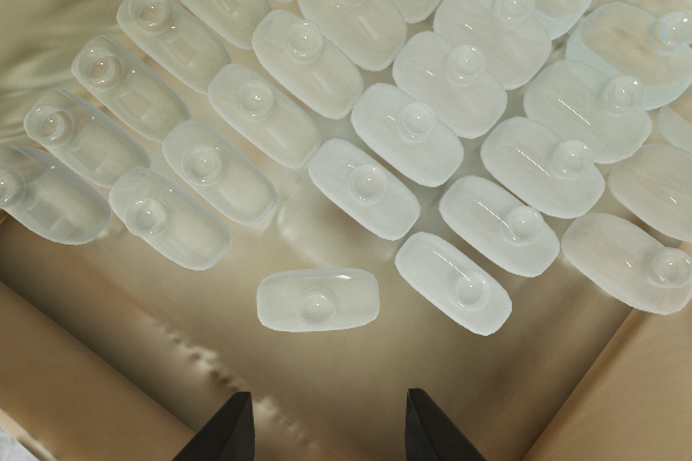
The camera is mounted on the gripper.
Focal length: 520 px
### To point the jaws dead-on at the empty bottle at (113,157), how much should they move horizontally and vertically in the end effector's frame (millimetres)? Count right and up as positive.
[-66, 31]

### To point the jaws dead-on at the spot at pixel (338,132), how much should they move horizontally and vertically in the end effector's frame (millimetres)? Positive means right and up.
[3, 30]

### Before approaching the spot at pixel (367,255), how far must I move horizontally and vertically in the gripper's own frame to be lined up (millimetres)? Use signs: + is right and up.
[13, -11]

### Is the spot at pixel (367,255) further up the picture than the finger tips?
Yes.

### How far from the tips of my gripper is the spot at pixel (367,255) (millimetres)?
90

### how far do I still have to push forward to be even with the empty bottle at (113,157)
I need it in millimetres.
74

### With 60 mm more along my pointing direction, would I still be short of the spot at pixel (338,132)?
Yes.

